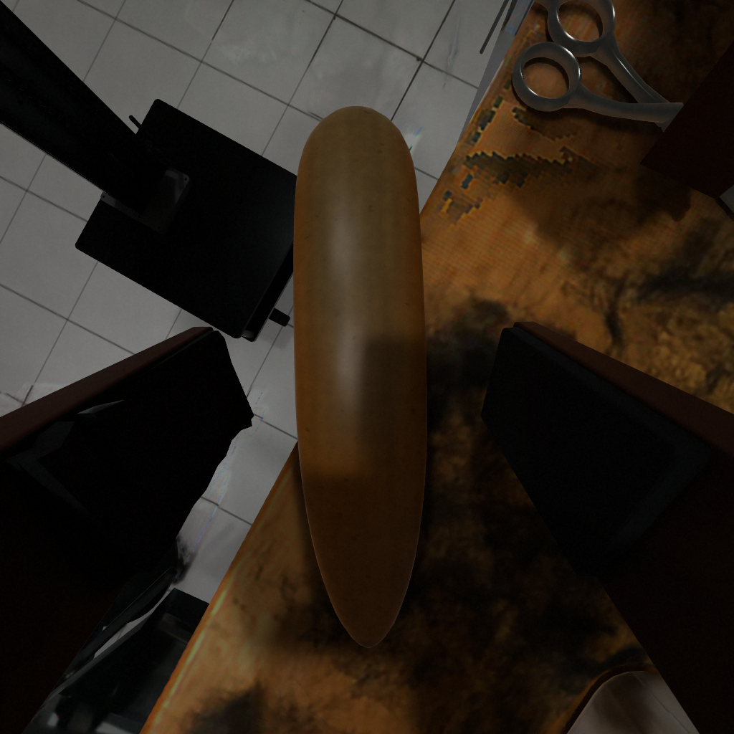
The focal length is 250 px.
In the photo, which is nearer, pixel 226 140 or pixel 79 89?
pixel 79 89

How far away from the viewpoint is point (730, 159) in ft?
0.246

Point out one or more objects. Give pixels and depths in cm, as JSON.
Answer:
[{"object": "silver thinning shears", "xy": [661, 115], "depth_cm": 9.1}, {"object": "large brown brush", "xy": [361, 536], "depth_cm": 5.6}]

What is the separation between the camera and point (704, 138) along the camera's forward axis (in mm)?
76

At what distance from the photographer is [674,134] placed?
0.081 meters

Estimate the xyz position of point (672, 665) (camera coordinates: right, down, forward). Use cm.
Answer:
(3.3, 3.2, 2.6)

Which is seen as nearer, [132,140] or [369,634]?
[369,634]

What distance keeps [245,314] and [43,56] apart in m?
0.489

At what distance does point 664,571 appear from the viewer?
27 mm

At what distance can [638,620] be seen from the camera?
0.030 metres

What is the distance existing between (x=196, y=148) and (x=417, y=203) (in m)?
0.952

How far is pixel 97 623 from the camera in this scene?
32mm

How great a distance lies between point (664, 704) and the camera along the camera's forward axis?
3.29 inches

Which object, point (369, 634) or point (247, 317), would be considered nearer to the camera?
point (369, 634)

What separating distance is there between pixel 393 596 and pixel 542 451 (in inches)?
2.03

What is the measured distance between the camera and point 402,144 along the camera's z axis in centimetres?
6.3

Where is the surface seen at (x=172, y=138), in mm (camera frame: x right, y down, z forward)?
(-532, -624, 671)

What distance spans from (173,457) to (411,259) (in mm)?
61
